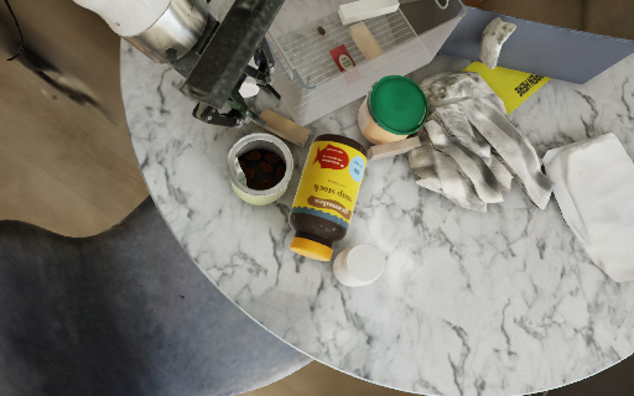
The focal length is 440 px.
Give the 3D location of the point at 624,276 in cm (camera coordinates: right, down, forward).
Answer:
(46.4, 11.9, 66.9)

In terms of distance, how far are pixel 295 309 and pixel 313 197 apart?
16.0 centimetres

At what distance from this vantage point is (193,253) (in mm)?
601

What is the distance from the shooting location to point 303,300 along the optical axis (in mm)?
605

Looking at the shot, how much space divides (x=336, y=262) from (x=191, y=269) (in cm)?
43.0

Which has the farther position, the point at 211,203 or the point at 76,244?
the point at 76,244

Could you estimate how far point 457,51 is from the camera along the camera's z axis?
0.703 m

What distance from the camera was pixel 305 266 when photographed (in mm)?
616

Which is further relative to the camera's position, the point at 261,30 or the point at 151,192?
the point at 151,192

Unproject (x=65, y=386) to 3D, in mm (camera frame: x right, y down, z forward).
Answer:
(-354, 266, 624)

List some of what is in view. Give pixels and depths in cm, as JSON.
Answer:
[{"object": "wooden block", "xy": [281, 129], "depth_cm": 64.1}, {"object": "small jar", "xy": [379, 134], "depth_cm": 63.1}, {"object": "green lid", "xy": [393, 111], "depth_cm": 60.9}]

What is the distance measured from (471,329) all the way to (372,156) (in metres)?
0.282

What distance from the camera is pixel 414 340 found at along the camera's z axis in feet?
2.003

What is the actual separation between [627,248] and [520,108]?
268 millimetres

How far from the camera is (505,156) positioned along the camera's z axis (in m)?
0.646

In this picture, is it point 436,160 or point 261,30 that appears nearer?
point 261,30

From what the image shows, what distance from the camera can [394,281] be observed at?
2.054 ft

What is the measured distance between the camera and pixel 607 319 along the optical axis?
25.65 inches
